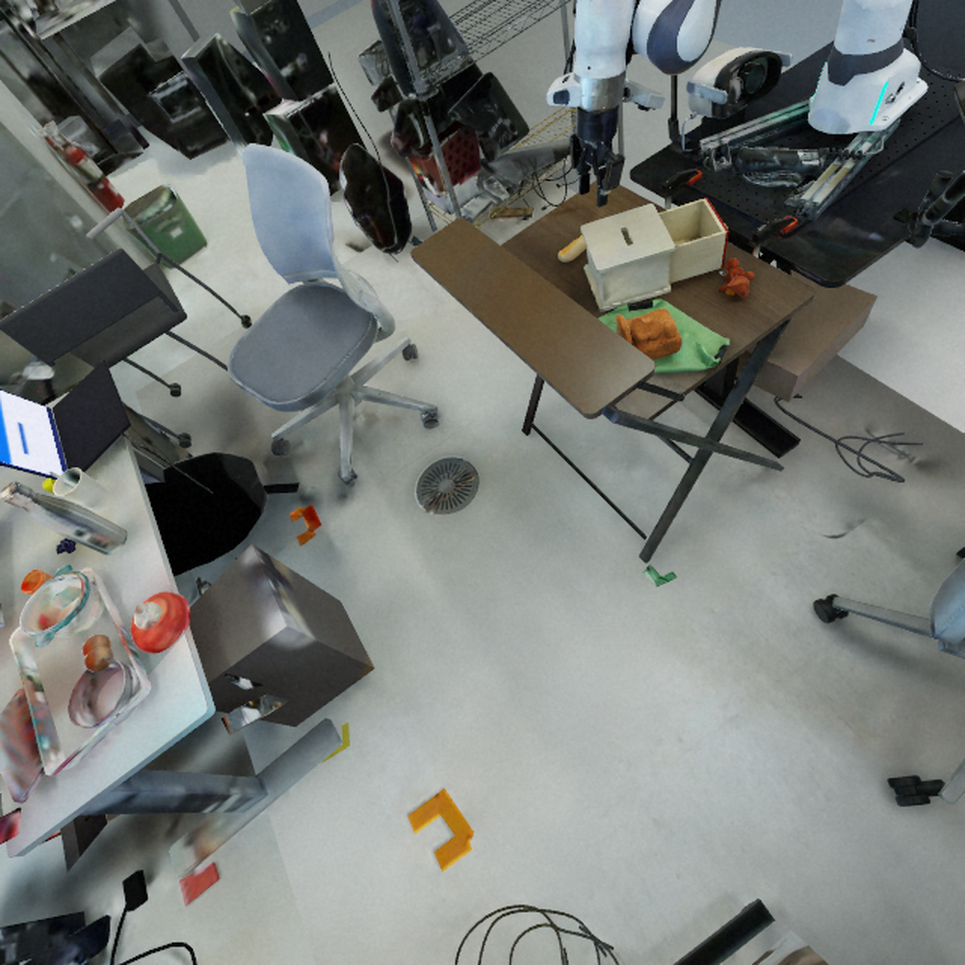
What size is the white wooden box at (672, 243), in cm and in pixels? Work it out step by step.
Real span ≈ 29.3 cm
Edges: (585, 270), (727, 227)
Span in pixels = √((727 - 585)² + (270 - 227)²) = 148 px
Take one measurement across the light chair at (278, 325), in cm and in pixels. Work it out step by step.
Real span ≈ 51.7 cm
Edges: (230, 351), (365, 279)
Span in pixels = √((365 - 230)² + (351 - 279)²) = 153 px
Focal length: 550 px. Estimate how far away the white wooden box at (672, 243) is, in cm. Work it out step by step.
Depth = focal length × real span / span in pixels = 550 × 29.3 / 148 = 108.9 cm
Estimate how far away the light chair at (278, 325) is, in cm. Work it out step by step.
Depth = focal length × real span / span in pixels = 550 × 51.7 / 153 = 185.8 cm
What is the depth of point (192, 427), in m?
2.35
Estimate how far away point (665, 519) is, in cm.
147.0
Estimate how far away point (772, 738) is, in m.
1.31
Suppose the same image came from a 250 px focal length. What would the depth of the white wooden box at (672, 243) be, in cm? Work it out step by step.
Depth = focal length × real span / span in pixels = 250 × 29.3 / 148 = 49.5 cm
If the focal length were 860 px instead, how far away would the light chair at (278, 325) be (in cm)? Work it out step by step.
Depth = focal length × real span / span in pixels = 860 × 51.7 / 153 = 290.6 cm
